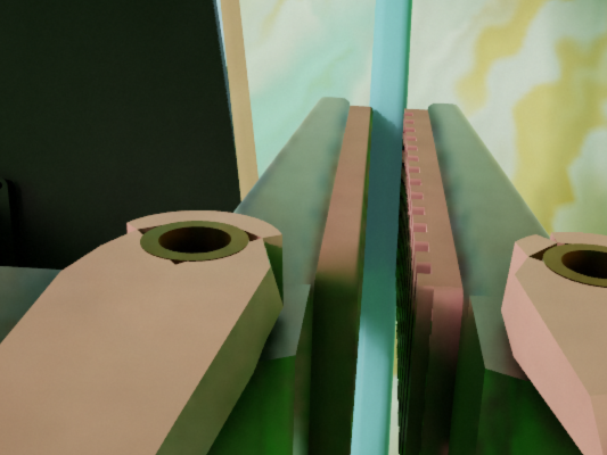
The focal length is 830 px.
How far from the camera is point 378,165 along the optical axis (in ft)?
0.350

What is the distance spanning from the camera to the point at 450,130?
0.306ft

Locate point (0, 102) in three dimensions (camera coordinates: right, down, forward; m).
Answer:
(-0.263, -0.109, 0.738)

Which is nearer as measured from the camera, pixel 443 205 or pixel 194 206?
pixel 443 205

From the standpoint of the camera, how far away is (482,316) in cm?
4.9

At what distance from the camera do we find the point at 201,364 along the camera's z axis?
3.4 cm

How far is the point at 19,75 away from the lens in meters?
0.736

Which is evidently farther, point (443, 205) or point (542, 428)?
point (443, 205)

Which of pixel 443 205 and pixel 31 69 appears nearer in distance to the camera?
pixel 443 205

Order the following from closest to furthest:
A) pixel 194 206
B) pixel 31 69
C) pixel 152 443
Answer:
pixel 152 443
pixel 194 206
pixel 31 69

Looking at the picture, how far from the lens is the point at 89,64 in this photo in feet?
2.370

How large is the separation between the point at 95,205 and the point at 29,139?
8.6cm

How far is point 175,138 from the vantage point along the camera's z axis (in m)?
0.697

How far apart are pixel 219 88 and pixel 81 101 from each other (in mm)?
123

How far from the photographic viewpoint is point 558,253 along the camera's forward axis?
0.046 m

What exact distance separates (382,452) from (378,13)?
57 millimetres

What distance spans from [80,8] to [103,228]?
0.194m

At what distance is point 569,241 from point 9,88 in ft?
2.462

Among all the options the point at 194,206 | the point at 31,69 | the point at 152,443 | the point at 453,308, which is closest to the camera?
the point at 152,443

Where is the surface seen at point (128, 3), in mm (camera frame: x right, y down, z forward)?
(-150, -192, 720)

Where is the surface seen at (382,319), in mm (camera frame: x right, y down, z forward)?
(10, 11, 104)

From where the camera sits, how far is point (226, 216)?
5.1cm
